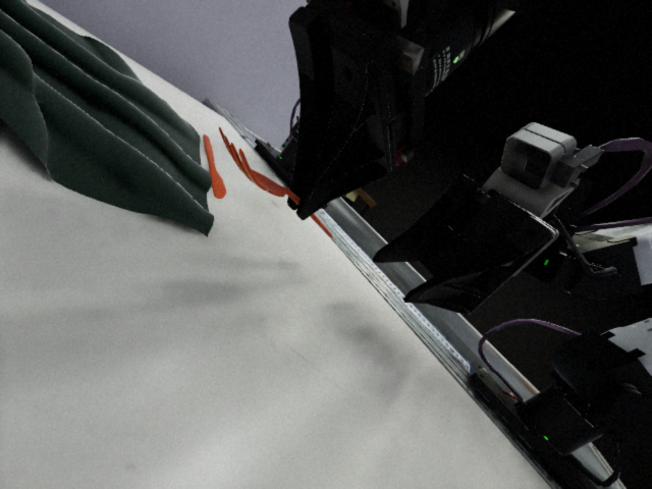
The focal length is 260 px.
Checking: how far is the spot at x=602, y=238 from my camera right now in centimeters?
=> 28.9 centimetres
Checking: how far is the orange fork at x=266, y=181 from my camera right now in centimeters?
=> 17.4 centimetres
Checking: how far is the spot at x=490, y=216 from my camera right now in centimeters?
=> 24.4 centimetres
Checking: how far is the spot at x=178, y=317 from my camera right now in centimeters?
=> 13.9 centimetres
Checking: how far is the dark green napkin at x=122, y=126 from my camera right now in centimeters?
=> 23.9 centimetres
Checking: how far is the spot at x=379, y=454 from my camera right now in centimeters?
=> 16.2 centimetres
From the dark green napkin at x=122, y=126, how far is the orange fork at x=266, y=181 in centimeters?
=> 17.2 centimetres
Depth comparison between the spot at x=20, y=15 and the spot at x=131, y=16: which is farther?
=> the spot at x=131, y=16
